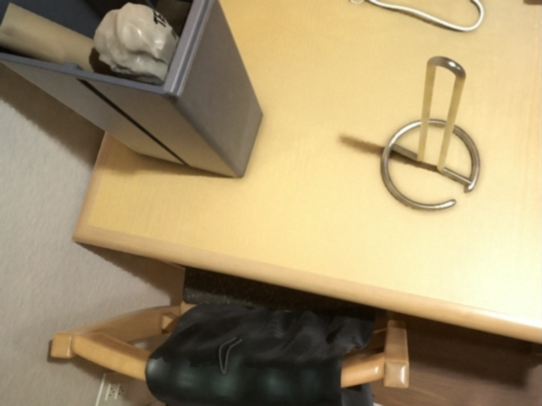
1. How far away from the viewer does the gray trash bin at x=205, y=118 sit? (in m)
0.695 meters
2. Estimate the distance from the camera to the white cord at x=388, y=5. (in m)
0.930 meters
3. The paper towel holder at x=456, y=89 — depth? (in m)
0.604 meters
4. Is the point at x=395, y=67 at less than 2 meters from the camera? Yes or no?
yes
